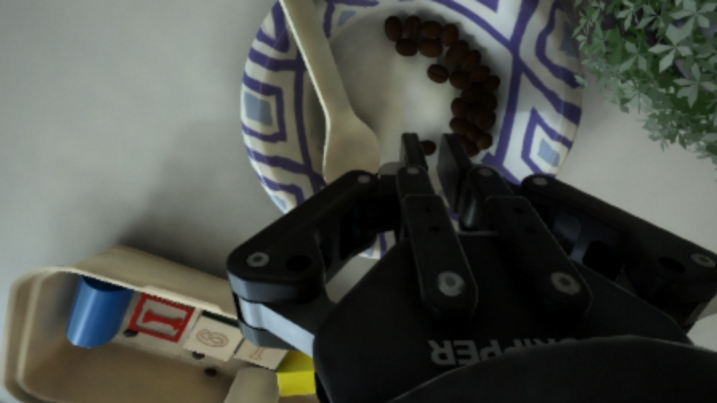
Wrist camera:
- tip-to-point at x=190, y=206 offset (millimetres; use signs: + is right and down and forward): (-137, +46, +26)
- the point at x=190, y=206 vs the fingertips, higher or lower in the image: lower
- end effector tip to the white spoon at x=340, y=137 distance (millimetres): 43
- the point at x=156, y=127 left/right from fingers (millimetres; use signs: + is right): -141
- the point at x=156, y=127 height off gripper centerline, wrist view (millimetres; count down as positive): -5
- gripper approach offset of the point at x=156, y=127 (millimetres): 26
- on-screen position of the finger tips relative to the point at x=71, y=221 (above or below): above
